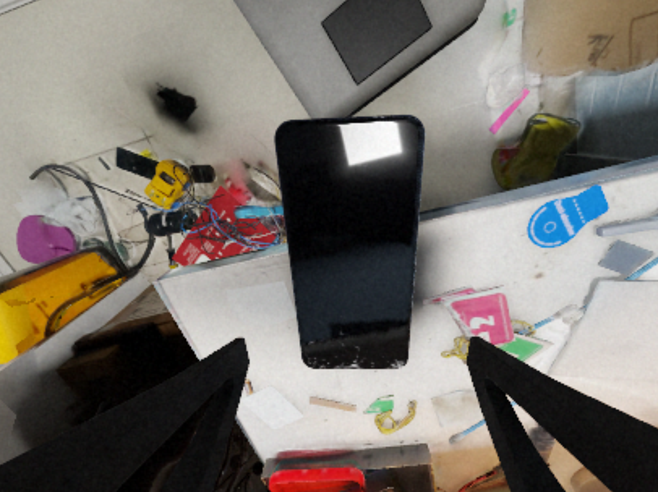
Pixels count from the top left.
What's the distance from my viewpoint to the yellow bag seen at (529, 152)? 786 millimetres
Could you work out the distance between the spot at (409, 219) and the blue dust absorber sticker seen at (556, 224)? 86 millimetres
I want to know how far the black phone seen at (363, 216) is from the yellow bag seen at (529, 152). 905 millimetres
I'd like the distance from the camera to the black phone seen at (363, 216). 149 millimetres
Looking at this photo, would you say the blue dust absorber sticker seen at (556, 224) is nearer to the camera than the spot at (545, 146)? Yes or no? yes
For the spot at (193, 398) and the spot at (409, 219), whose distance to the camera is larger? the spot at (409, 219)
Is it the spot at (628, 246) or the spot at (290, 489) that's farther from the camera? the spot at (290, 489)
